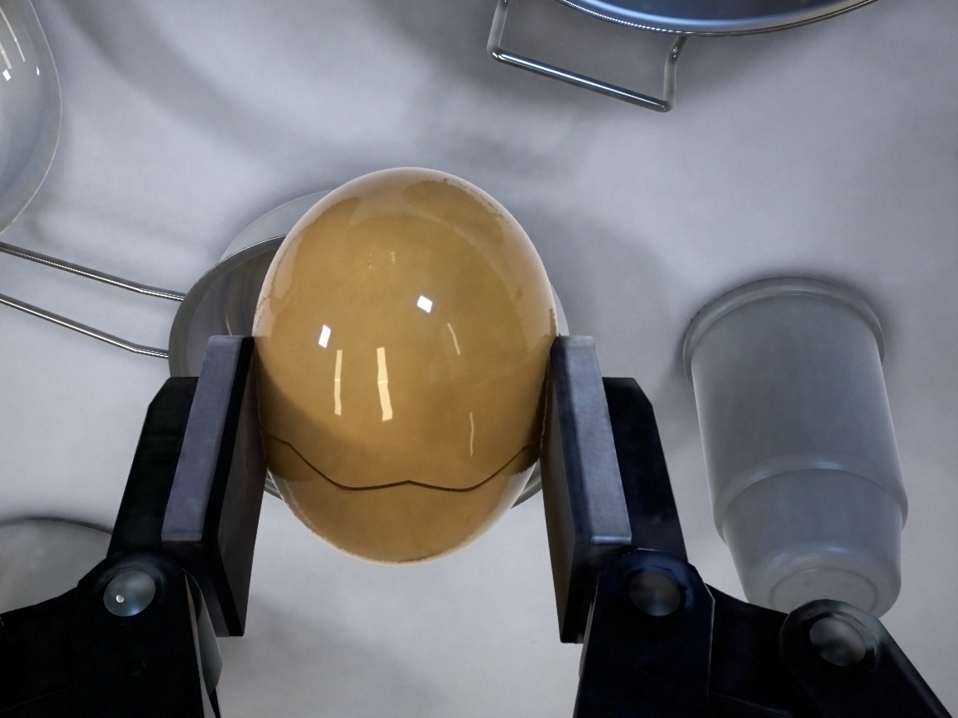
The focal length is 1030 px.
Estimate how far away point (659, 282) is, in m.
0.24
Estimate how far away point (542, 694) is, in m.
0.37
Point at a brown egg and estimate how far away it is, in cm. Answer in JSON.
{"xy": [418, 316], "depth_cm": 12.6}
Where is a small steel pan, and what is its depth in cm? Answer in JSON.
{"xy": [225, 293], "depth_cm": 26.2}
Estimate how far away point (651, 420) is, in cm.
13.4
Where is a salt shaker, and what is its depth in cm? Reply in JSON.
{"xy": [802, 417], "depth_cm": 20.7}
